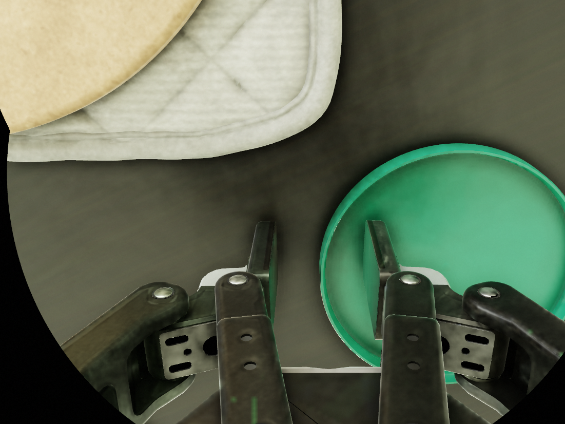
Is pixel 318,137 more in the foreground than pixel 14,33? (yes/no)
no

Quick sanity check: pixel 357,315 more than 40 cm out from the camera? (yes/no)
no

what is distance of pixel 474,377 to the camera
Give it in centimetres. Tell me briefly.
I'd say 14.4 cm.

